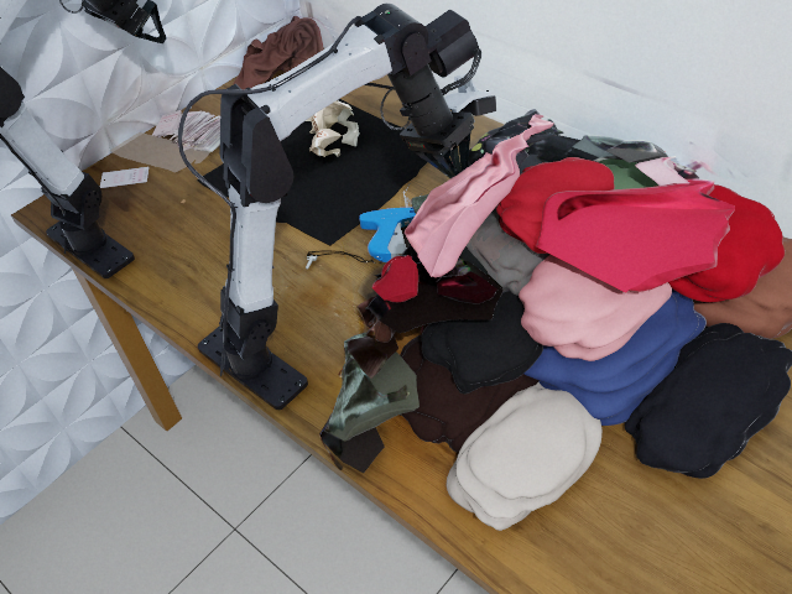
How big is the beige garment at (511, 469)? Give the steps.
True size: about 22.2 cm
Edge pixels: (470, 510), (579, 402)
Size in pixels = sqrt((579 - 470)^2 + (510 - 402)^2) = 153 px
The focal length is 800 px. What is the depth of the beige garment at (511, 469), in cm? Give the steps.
Distance = focal length * true size / size in pixels = 800 * 22.2 / 153 = 116.1 cm
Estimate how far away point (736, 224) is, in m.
1.190
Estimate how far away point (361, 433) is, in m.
1.181
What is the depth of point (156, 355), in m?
2.137
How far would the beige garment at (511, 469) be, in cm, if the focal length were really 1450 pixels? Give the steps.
Distance = focal length * true size / size in pixels = 1450 * 22.2 / 153 = 210.4 cm
